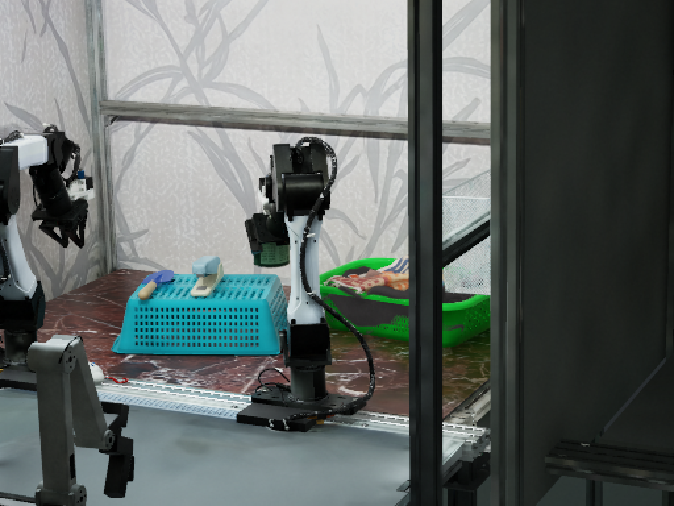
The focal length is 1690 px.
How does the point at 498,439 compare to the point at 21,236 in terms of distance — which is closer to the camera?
the point at 498,439

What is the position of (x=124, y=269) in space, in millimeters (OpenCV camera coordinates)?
(-502, 39, 3993)

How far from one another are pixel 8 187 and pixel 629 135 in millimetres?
1128

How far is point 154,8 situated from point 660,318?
134.5 centimetres

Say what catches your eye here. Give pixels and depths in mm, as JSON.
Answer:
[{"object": "blue toy shovel", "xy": [161, 277], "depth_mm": 3493}, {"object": "dark grey cloth", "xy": [367, 310], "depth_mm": 3395}, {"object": "teal plastic basket", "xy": [261, 291], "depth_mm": 3385}]

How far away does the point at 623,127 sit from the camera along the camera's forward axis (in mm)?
3040

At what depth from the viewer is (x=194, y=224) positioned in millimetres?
3949

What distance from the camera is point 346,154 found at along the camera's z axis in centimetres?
374.2

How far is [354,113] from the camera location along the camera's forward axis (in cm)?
371.0

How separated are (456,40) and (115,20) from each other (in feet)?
2.752

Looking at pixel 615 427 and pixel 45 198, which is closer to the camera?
pixel 615 427

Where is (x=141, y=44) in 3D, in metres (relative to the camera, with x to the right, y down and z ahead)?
(-0.449, -0.480, 3.891)

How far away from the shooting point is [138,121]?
12.929 ft

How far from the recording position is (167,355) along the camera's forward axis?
10.945ft

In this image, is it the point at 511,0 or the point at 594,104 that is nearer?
the point at 511,0

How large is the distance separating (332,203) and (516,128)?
143.0 centimetres

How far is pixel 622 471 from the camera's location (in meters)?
2.720

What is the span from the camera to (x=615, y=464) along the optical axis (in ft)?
8.958
